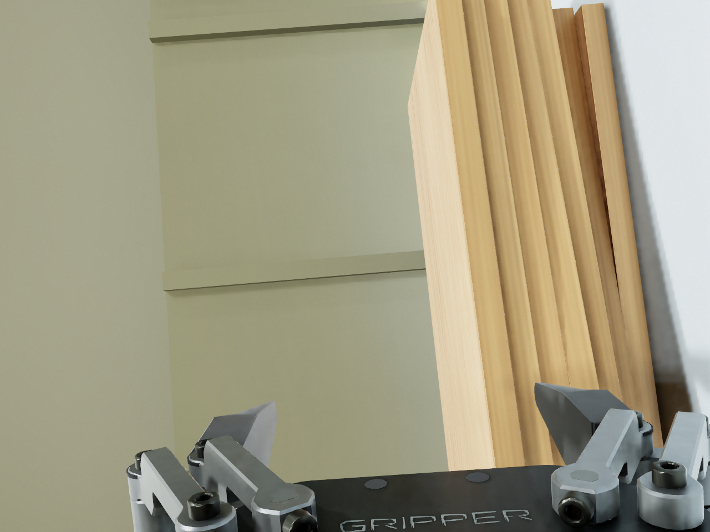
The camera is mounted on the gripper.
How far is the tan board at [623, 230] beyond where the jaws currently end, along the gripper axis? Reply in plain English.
Still 108 mm.
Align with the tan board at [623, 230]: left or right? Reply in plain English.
Hmm, right.
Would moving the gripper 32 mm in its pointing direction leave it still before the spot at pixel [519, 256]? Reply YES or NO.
YES
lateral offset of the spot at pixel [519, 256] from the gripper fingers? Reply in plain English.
Probably 49 mm to the right.
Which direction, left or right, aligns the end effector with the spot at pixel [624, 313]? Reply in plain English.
The answer is right.
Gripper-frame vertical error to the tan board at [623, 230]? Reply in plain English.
Move 46 mm up.
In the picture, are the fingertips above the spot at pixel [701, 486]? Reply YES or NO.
YES.
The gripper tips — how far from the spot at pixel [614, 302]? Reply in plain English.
Roughly 145 mm.
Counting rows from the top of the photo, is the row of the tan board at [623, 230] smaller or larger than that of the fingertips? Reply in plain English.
The row number is smaller for the tan board at [623, 230].
